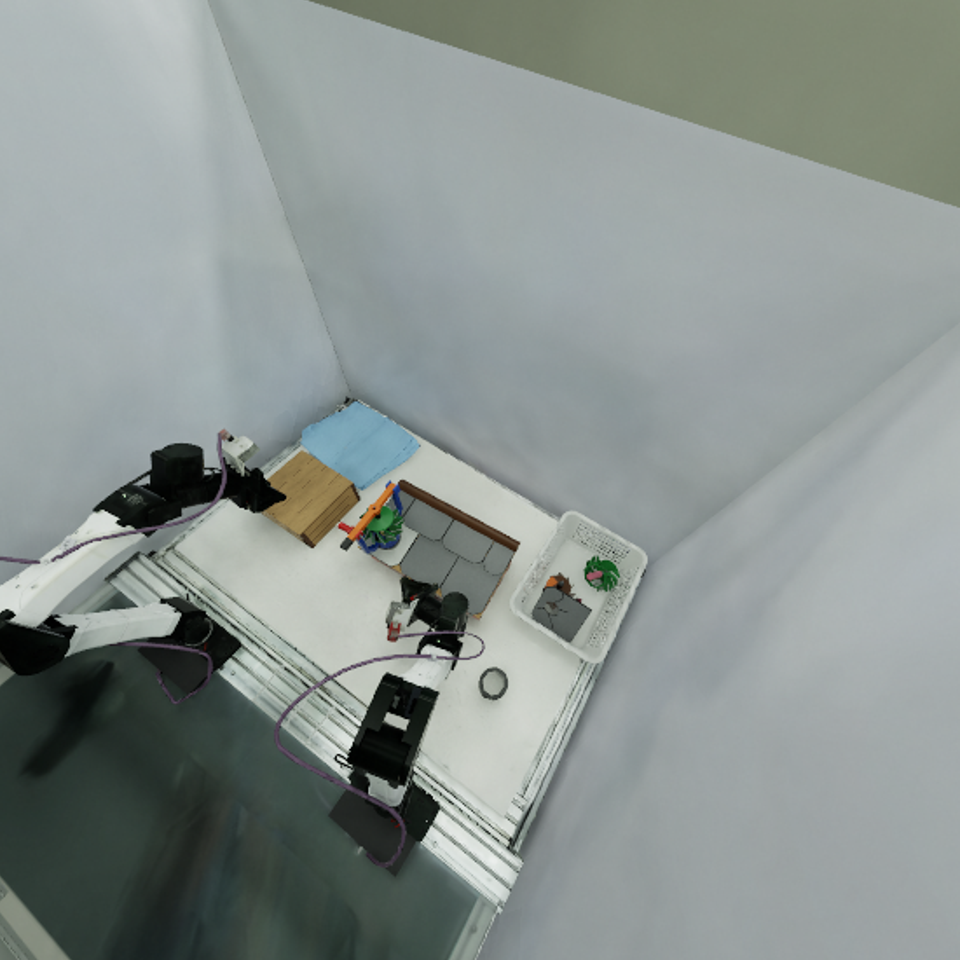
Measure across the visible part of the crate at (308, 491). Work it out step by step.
Actual size ≈ 20.9 cm
Edges: (285, 530), (329, 467)
Size in the image = √((329 - 285)² + (530 - 467)²) = 77 px
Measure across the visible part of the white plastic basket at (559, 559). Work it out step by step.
Actual size ≈ 26.2 cm
Edges: (537, 556), (624, 612)
Size in the image = √((624 - 537)² + (612 - 556)²) = 103 px
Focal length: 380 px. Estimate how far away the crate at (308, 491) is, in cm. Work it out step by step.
Distance = focal length · actual size / size in the image = 380 · 20.9 / 77 = 103.1 cm
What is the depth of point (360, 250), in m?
0.889
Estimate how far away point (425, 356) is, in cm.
104.6
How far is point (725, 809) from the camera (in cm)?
36.7
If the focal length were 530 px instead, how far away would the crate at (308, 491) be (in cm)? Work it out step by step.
Distance = focal length · actual size / size in the image = 530 · 20.9 / 77 = 143.9 cm
